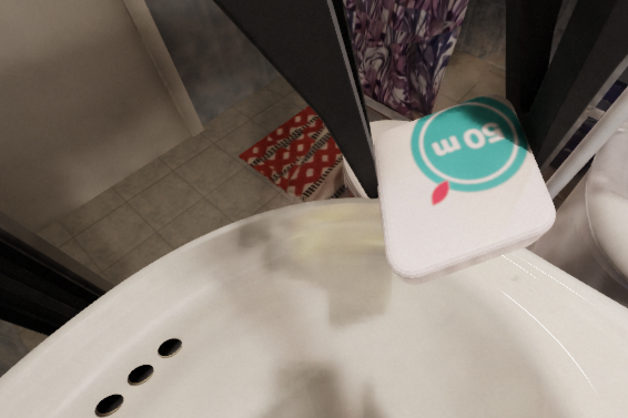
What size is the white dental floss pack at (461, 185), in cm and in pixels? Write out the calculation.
Physical size: about 4.0 cm
Edges: (380, 216), (534, 159)
Size in pixels = sqrt((534 - 380)^2 + (216 - 159)^2) = 164 px
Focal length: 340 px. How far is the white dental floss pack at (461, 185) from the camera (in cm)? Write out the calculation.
Depth = focal length * physical size / size in pixels = 340 * 4.0 / 164 = 8.3 cm
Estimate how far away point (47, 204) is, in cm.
117.1
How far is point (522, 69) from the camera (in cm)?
8.6
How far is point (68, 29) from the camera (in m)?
0.958
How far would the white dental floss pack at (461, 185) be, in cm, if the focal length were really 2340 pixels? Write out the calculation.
Depth = focal length * physical size / size in pixels = 2340 * 4.0 / 164 = 57.1 cm
